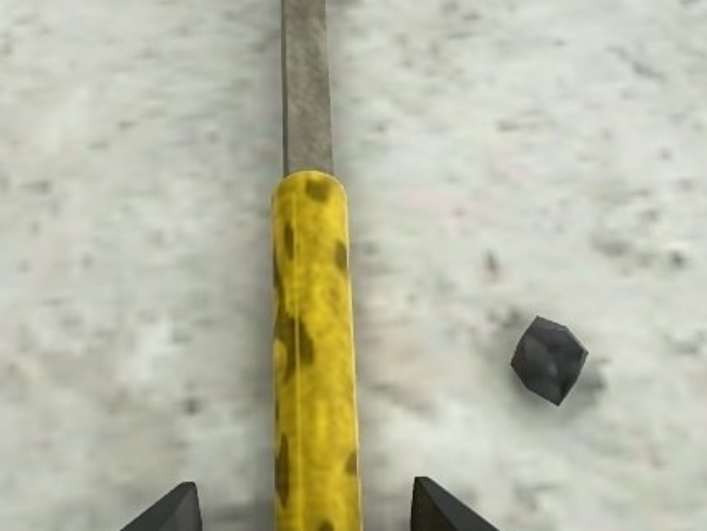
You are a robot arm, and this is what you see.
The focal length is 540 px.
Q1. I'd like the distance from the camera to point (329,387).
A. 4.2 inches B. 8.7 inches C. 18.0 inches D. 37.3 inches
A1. A

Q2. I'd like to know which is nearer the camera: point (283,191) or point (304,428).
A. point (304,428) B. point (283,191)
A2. A

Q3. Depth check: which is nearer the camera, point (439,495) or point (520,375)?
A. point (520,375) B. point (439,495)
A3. B

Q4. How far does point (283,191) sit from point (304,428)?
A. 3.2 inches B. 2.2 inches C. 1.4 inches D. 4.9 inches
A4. B

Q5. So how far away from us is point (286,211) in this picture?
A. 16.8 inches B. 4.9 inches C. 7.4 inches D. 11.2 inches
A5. B

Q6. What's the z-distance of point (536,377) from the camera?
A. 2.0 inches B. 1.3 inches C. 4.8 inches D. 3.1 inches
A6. C

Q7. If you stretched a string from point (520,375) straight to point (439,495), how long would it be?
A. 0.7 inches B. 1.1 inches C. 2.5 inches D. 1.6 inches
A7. D

